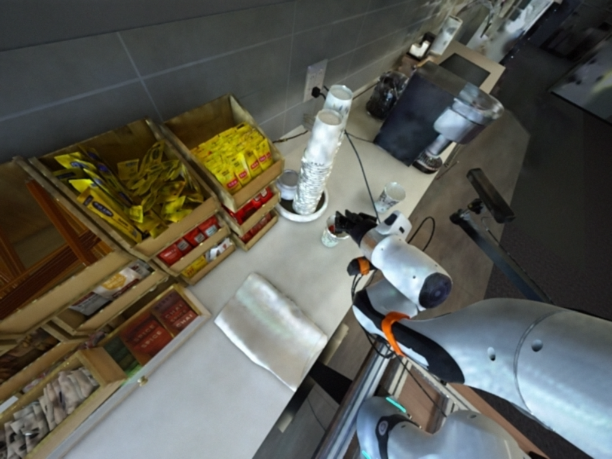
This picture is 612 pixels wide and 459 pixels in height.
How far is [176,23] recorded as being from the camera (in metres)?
0.328

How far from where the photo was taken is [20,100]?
0.259 m

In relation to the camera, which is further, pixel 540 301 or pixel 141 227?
pixel 540 301

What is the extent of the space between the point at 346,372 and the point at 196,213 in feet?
4.717

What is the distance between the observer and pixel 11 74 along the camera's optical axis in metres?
0.242

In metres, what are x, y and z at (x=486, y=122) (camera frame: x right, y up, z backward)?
(0.672, 0.400, -0.723)

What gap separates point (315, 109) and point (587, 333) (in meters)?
0.945

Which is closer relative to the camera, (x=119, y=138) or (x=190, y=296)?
(x=119, y=138)

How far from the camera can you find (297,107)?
2.432 feet

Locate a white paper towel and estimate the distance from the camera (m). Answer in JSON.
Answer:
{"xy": [261, 315], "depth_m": 0.579}

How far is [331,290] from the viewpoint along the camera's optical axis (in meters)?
0.652

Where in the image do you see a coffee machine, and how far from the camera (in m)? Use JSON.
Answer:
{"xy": [432, 101], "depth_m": 0.769}

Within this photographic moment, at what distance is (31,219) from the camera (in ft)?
1.043

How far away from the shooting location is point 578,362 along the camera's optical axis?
14.9 cm

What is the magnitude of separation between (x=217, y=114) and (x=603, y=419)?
610 millimetres

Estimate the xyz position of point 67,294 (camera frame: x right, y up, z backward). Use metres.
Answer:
(-0.357, -0.097, -0.290)

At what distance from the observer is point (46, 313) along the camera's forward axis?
285 millimetres

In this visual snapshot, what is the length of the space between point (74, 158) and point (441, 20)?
2.218 metres
